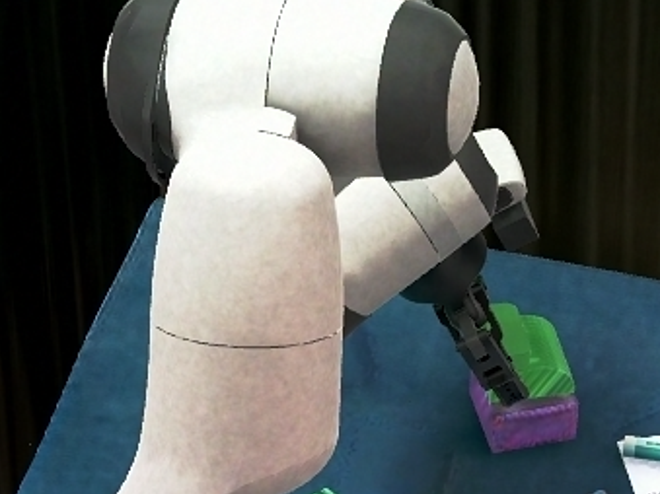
**How far away from the viewer does point (123, 444) sit?**
Roughly 2.82 m

**How far is point (92, 458) from me, looking through this camera?**
Roughly 2.81 m

**Which of point (90, 351) and point (256, 417) is at the greater distance from the camera?**
Point (90, 351)

